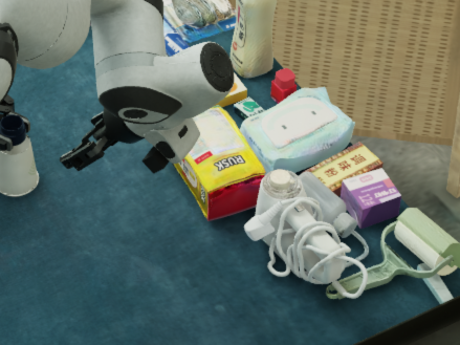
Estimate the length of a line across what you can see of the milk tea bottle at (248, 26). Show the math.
Physical size ≈ 6.1 cm
Endpoints: (235, 26), (272, 28)
Size in the image = √((272 - 235)² + (28 - 26)²) = 37 px
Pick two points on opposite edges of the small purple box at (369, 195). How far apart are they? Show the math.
Physical size ≈ 7.8 cm
Endpoints: (362, 174), (380, 222)
Size in the image = √((380 - 362)² + (222 - 174)²) = 51 px
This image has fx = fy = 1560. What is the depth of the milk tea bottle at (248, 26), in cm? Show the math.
Distance = focal length · physical size / size in the image = 1560 · 6.1 / 37 = 257.2 cm
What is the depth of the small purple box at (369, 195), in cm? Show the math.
Distance = focal length · physical size / size in the image = 1560 · 7.8 / 51 = 238.6 cm
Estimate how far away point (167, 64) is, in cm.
203.4
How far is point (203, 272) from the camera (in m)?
2.320
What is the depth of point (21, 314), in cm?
227.3
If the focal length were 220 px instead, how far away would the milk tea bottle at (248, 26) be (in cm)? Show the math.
Distance = focal length · physical size / size in the image = 220 · 6.1 / 37 = 36.3 cm
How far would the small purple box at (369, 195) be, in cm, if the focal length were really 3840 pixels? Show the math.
Distance = focal length · physical size / size in the image = 3840 · 7.8 / 51 = 587.3 cm
